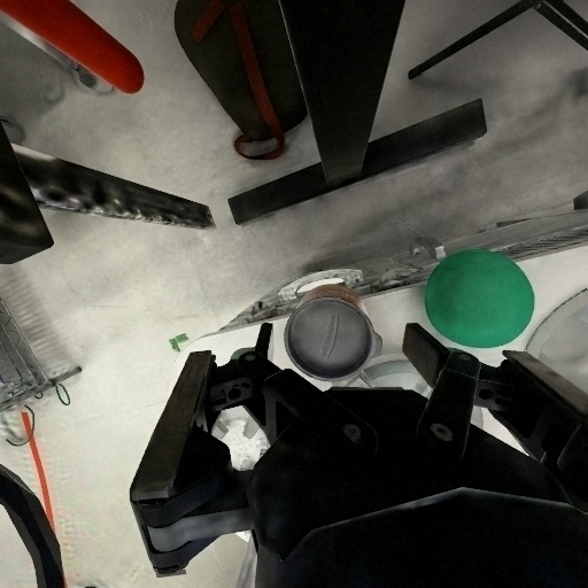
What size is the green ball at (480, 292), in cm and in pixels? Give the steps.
Actual span ~ 6.9 cm
Edges: (480, 248), (480, 348)
Span in the image = 348 - 248 = 100 px
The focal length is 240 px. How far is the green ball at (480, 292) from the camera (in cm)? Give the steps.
Depth = focal length * actual span / span in the image = 240 * 6.9 / 100 = 16.6 cm
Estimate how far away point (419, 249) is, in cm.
40.0
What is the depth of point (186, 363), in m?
0.099
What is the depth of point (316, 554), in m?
0.037
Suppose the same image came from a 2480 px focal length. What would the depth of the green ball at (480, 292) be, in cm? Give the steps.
Depth = focal length * actual span / span in the image = 2480 * 6.9 / 100 = 171.1 cm
